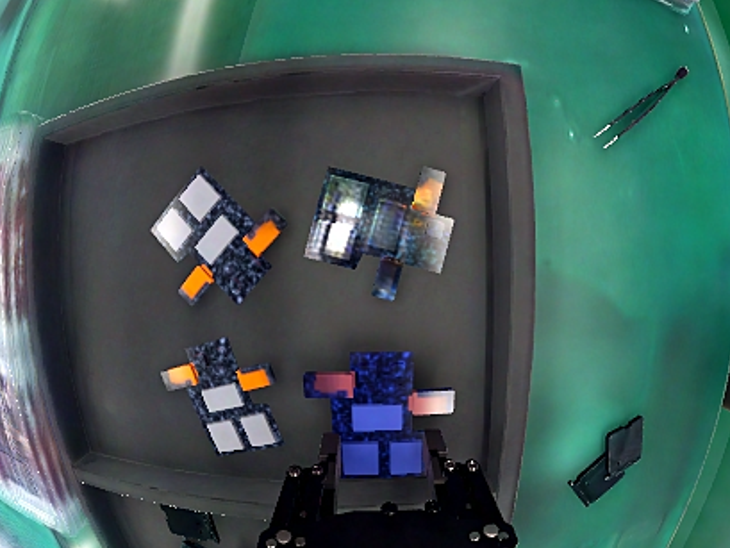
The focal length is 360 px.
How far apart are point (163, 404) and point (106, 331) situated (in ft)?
0.197

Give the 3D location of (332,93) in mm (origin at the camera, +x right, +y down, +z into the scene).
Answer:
(-19, -97, 178)

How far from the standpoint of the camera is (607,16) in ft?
0.582

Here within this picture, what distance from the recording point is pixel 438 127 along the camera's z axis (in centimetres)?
17.8

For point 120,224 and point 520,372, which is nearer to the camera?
point 520,372

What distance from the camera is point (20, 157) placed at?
0.159 m

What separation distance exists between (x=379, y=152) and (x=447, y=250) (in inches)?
2.45

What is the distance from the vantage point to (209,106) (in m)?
0.179

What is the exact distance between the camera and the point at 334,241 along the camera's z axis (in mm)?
180

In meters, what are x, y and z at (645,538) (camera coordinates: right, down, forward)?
(0.272, 0.264, 0.206)

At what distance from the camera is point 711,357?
7.61 inches

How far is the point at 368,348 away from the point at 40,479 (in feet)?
1.004

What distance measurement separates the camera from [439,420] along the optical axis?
0.189 meters

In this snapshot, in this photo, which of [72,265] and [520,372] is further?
[72,265]

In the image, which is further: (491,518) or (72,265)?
(72,265)

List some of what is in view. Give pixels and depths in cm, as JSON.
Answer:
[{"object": "circuit board", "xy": [377, 448], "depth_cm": 16.3}, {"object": "dark notched plate", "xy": [623, 448], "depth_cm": 19.0}, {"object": "black tweezers", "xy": [680, 74], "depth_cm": 17.1}]

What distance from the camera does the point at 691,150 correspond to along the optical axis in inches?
7.20

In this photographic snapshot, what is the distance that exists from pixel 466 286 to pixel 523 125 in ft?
0.290
